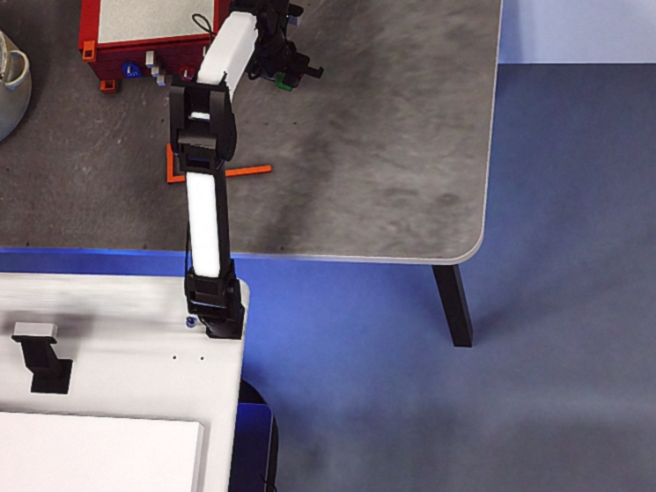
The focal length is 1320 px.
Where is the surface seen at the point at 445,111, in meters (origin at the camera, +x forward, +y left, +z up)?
(2.288, -0.204, 0.233)

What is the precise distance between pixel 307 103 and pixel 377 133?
0.462 ft

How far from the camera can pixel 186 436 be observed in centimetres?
211.9

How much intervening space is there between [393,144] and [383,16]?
256mm

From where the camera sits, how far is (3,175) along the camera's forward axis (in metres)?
2.391

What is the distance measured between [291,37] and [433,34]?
0.257 m

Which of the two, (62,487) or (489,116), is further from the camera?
(489,116)

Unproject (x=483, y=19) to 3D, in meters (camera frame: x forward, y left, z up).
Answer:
(2.339, -0.275, 0.399)

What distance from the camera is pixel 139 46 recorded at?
2320mm

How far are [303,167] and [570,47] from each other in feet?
3.318

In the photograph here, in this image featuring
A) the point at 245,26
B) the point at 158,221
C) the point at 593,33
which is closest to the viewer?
the point at 245,26

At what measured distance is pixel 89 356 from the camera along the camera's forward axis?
2232 mm

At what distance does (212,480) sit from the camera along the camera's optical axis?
2120 millimetres

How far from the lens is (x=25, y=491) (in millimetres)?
2129

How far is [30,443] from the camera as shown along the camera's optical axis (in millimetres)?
2158

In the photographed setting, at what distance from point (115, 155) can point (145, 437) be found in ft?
1.757

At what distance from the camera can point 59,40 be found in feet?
8.123

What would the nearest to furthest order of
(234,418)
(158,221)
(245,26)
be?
(245,26) < (234,418) < (158,221)

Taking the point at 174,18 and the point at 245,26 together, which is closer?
the point at 245,26

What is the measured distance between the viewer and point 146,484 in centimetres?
210.1

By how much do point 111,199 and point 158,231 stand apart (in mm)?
111

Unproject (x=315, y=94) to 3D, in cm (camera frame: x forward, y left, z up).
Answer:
(234.2, 2.2, 26.8)
